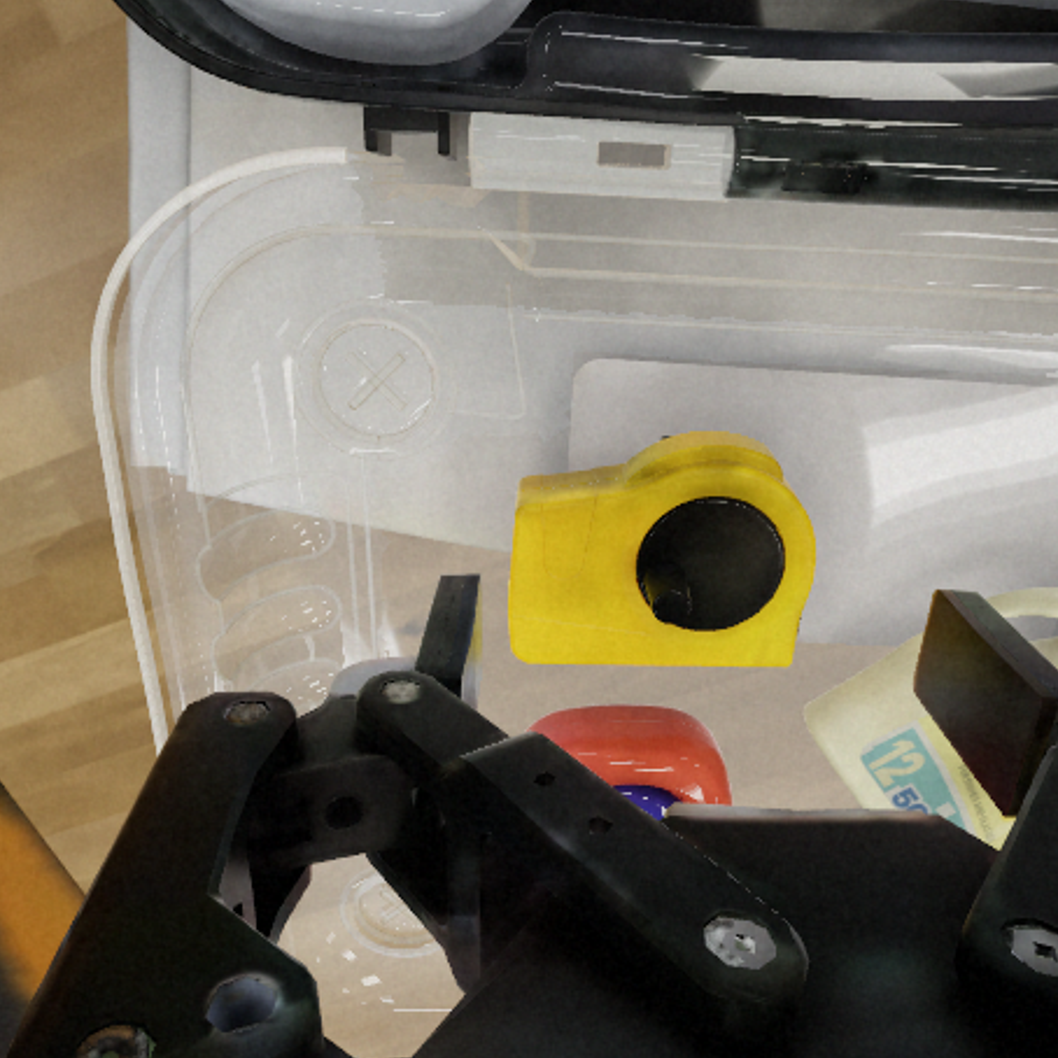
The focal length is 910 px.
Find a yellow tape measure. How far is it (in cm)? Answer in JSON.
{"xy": [679, 546], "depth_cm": 18.3}
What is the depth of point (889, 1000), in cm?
7.8
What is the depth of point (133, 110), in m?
0.178
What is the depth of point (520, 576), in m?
0.187
